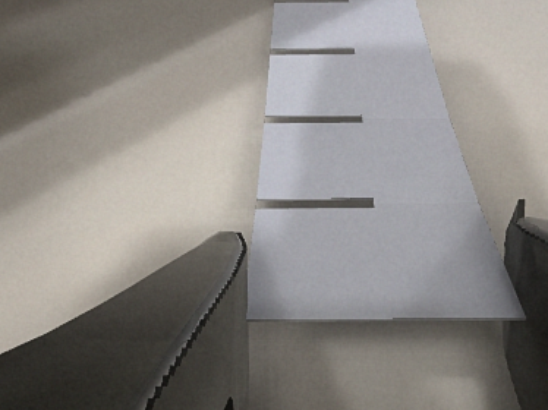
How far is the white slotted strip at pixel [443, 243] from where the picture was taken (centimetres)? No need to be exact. 7 cm
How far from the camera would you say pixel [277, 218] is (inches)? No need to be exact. 3 in
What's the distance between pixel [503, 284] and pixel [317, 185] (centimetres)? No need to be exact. 3 cm
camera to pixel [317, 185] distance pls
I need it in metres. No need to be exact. 0.08 m
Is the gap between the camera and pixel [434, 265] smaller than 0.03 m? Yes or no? no
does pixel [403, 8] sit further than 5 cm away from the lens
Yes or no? yes
